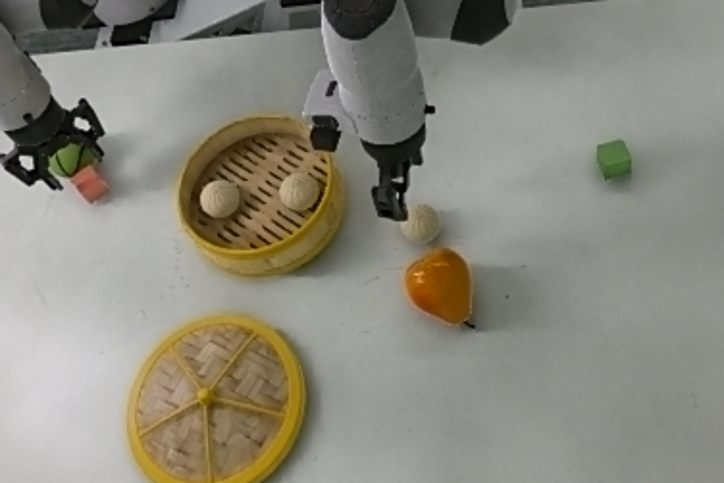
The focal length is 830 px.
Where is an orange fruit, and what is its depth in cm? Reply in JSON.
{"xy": [432, 293], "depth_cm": 96.9}
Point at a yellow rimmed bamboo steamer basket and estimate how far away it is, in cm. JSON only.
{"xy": [318, 231], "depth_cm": 107.8}
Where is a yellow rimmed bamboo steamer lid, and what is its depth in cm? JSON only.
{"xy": [251, 389], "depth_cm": 97.9}
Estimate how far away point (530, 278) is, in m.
1.028
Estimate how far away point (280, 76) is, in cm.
129.1
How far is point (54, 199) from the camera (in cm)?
123.0
